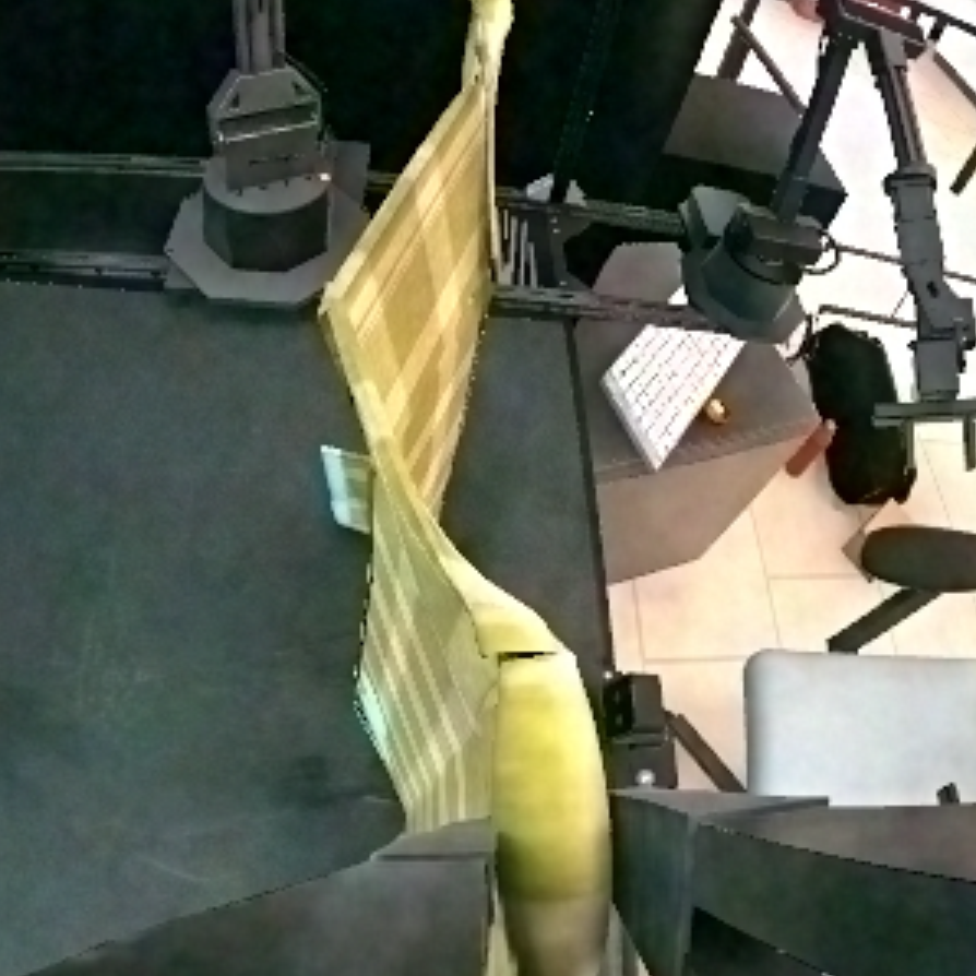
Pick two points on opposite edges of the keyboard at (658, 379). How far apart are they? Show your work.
Physical size ≈ 13.7 cm
Endpoints: (622, 354), (700, 408)
Size in the image = √((700 - 622)² + (408 - 354)²) = 95 px
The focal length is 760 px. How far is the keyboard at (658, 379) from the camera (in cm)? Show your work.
Depth = focal length × physical size / size in the image = 760 × 13.7 / 95 = 109.6 cm
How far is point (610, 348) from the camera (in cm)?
112.4
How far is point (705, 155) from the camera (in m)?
1.838
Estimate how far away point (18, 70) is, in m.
0.720
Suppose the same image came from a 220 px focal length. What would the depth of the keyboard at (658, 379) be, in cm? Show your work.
Depth = focal length × physical size / size in the image = 220 × 13.7 / 95 = 31.7 cm
